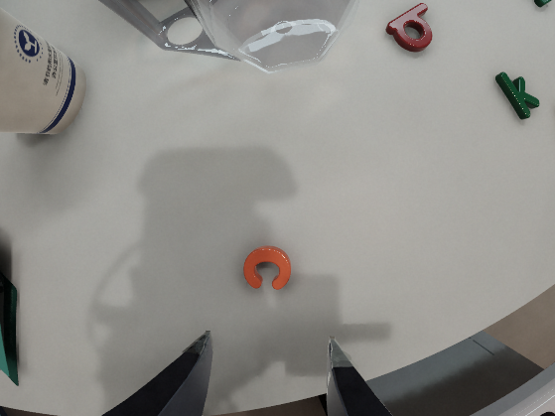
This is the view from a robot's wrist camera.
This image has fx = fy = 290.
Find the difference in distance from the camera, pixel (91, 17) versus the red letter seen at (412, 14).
2.3cm
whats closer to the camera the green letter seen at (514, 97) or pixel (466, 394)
the green letter seen at (514, 97)
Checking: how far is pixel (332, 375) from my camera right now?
7.7cm
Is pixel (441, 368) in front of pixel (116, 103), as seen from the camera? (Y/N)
N
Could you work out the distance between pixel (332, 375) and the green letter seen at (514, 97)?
17.5cm
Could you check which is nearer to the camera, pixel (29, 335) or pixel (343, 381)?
pixel (343, 381)
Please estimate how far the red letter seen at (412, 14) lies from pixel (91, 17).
21.1cm
